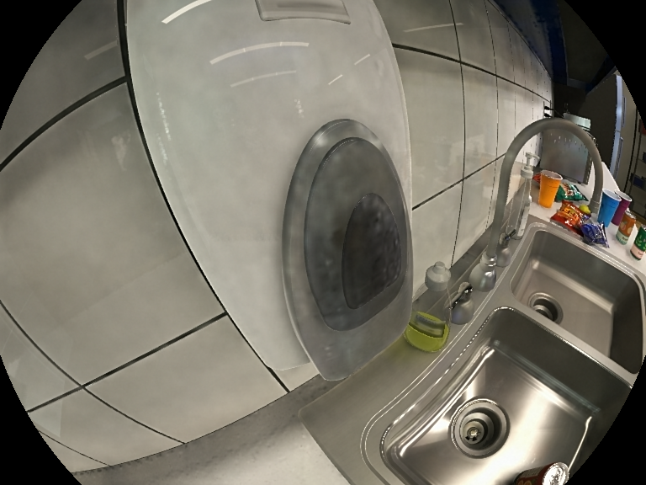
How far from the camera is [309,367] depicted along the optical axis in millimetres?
303

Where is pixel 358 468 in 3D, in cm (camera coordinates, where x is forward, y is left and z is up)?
(19.3, -4.4, -27.9)

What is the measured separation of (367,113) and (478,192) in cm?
45.6

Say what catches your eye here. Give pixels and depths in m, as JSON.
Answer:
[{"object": "faucet spout", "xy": [504, 186], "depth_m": 0.284}, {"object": "green snack bag", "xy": [572, 191], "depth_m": 0.532}, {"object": "orange red snack bag", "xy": [574, 214], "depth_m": 0.441}, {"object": "dish soap bottle", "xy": [425, 306], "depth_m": 0.272}, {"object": "dispenser", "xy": [340, 327], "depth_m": 0.107}, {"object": "orange cup", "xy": [546, 186], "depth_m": 0.534}]

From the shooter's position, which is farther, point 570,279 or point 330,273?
point 570,279

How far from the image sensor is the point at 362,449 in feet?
0.714

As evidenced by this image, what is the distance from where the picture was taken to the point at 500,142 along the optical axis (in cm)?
41.9

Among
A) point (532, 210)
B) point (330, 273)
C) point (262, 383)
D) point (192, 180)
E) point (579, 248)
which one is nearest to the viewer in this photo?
point (192, 180)

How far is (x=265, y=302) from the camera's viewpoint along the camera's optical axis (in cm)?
9.9

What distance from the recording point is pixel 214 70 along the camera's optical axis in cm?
5.3

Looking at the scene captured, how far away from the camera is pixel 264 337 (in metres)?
0.111

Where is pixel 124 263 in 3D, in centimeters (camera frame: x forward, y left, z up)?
(12.6, 14.3, -1.5)

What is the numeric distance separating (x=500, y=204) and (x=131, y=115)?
1.494 feet

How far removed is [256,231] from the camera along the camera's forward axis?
0.266ft

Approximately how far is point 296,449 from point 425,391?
198mm

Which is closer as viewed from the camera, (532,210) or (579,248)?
(579,248)

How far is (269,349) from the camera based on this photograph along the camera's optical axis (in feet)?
0.386

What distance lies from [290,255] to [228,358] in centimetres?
19.5
